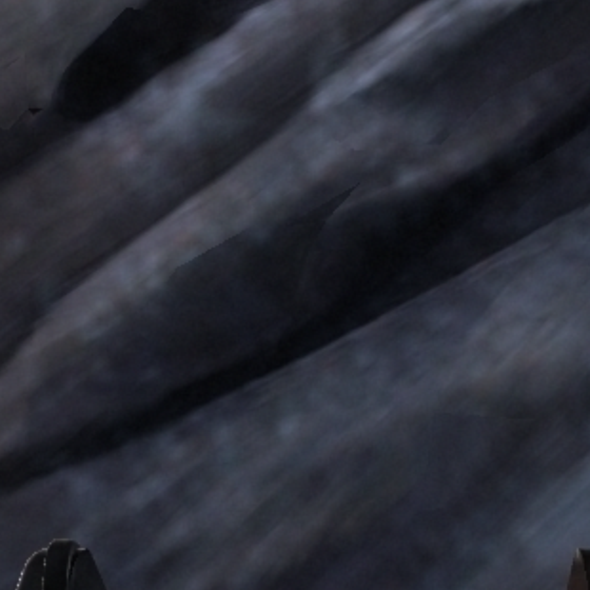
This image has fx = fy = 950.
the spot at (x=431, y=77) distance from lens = 9 inches.
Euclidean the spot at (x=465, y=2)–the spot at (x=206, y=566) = 6 inches.
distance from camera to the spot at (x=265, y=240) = 9 inches.
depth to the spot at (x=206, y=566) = 8 inches.
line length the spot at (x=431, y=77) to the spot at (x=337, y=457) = 4 inches.
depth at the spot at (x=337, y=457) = 8 inches.
